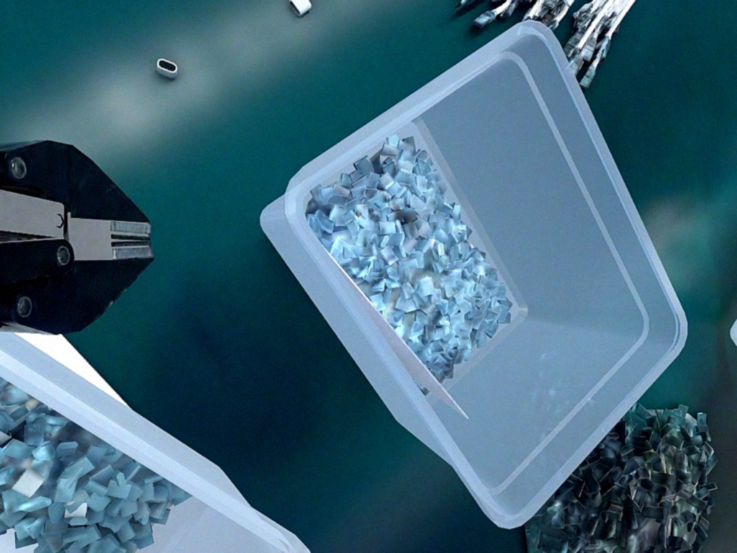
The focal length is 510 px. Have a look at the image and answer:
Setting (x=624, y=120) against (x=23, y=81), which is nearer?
(x=23, y=81)

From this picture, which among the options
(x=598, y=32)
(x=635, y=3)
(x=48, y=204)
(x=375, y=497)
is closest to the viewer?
(x=48, y=204)

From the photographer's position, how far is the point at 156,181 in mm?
294

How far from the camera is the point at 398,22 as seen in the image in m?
0.350

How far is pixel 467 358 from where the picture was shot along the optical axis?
37.5 cm

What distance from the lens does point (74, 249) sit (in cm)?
12.3

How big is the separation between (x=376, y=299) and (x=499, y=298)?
3.97 inches

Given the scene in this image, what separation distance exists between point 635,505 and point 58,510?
0.410 meters

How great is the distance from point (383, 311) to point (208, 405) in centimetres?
12.5

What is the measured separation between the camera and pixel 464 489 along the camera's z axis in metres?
0.388

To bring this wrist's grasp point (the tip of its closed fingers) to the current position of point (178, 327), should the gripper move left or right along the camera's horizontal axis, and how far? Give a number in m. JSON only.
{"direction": "left", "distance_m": 0.031}

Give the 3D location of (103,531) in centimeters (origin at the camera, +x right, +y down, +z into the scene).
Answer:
(-14.1, 13.6, 27.4)

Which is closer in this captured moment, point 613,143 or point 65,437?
point 65,437

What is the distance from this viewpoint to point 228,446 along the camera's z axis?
31.7 centimetres

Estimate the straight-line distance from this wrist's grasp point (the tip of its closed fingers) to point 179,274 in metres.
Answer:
0.148

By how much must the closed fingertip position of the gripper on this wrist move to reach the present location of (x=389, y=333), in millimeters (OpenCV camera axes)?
(91, 39, 97)

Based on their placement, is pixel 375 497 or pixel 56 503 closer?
pixel 56 503

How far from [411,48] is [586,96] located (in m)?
0.162

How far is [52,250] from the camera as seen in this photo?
11.6cm

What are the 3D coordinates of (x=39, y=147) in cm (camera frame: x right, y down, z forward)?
(-7.1, -2.8, 11.2)

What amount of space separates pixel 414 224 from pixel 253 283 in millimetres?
110

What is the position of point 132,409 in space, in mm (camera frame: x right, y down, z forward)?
(-135, 76, 295)

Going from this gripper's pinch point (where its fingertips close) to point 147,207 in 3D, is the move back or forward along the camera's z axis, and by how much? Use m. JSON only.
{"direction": "forward", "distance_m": 0.136}

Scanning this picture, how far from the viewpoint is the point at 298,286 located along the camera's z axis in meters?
0.330

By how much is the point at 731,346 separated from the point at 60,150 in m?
0.588

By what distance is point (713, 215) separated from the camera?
0.487 m

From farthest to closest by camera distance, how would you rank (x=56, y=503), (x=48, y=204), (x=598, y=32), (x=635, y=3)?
(x=635, y=3)
(x=598, y=32)
(x=56, y=503)
(x=48, y=204)
